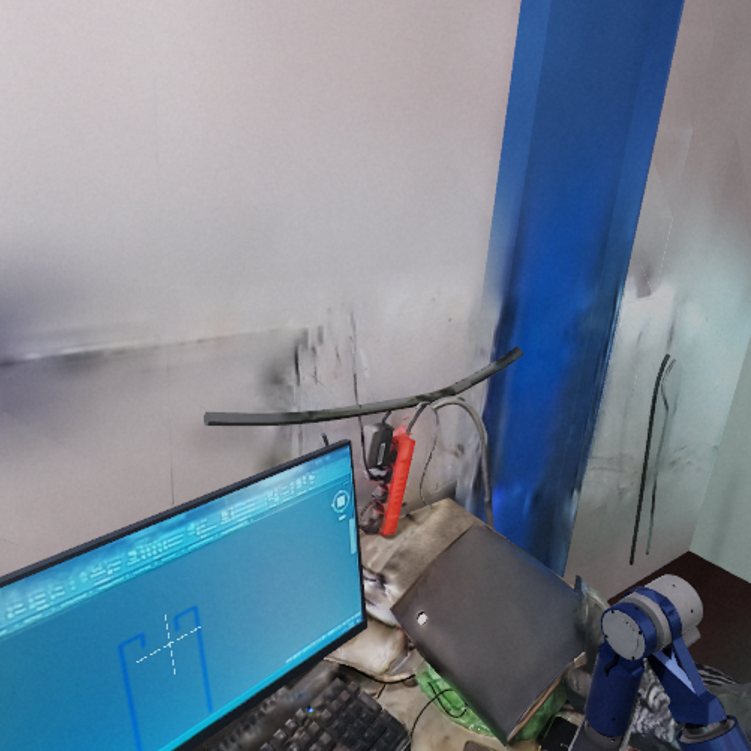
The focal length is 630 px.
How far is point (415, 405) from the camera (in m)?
1.228
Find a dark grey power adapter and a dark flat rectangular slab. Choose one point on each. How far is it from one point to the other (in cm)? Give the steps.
Dark grey power adapter: pixel (378, 435), depth ≈ 117.6 cm
Dark flat rectangular slab: pixel (525, 613), depth ≈ 99.8 cm
Offset in the image plane ≈ 34.7 cm
Depth offset = 117.6 - 99.8 = 17.8 cm
Total distance = √(offset in the image plane² + depth offset²) = √(34.7² + 17.8²) = 39.0 cm
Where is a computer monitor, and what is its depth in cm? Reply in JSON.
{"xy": [50, 696], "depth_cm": 60.5}
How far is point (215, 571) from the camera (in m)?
0.723
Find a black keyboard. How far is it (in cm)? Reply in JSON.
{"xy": [341, 727], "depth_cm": 84.2}
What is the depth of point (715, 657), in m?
2.036
